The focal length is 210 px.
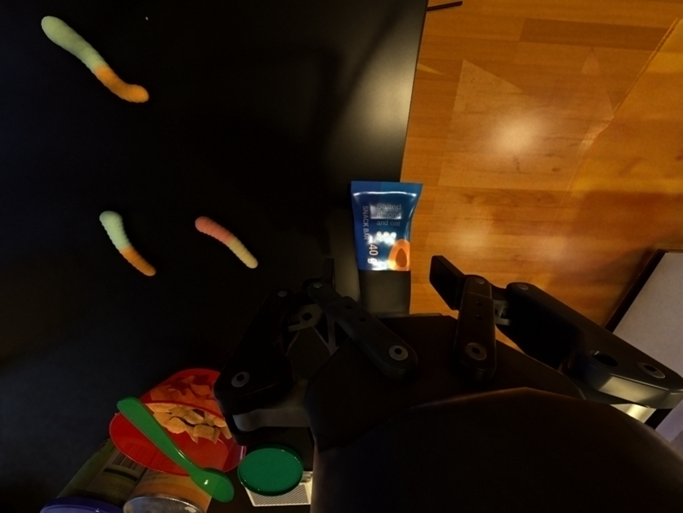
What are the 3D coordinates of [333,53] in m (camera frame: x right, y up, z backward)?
(-0.005, 0.122, -0.128)

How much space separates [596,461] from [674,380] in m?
0.07

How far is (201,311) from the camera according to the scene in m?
0.20

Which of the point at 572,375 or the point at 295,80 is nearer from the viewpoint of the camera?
the point at 572,375

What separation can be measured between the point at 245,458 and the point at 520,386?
14.83 inches

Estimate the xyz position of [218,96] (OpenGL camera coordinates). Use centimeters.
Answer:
(-7.9, 10.2, -13.6)

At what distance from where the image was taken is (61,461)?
302 mm

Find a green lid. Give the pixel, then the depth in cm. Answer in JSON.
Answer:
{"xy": [271, 469], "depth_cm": 29.5}

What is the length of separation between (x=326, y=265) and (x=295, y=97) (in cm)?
11.0

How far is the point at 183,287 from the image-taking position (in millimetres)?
191

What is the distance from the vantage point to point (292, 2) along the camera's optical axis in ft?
0.39

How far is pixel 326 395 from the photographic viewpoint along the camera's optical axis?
62 millimetres

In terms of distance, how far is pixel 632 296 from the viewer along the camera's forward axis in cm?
106.6

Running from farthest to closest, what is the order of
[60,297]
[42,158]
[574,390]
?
[60,297]
[42,158]
[574,390]

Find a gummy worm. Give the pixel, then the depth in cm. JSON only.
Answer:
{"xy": [216, 230], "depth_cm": 16.0}

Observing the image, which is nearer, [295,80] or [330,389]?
[330,389]

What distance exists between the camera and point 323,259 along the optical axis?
7.15 inches

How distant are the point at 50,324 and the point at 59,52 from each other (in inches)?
9.18

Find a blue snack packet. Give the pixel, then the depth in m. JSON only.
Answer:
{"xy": [388, 241], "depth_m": 0.160}

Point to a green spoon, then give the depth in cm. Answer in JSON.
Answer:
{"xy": [205, 481], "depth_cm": 22.0}

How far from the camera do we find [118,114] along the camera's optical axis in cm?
13.9
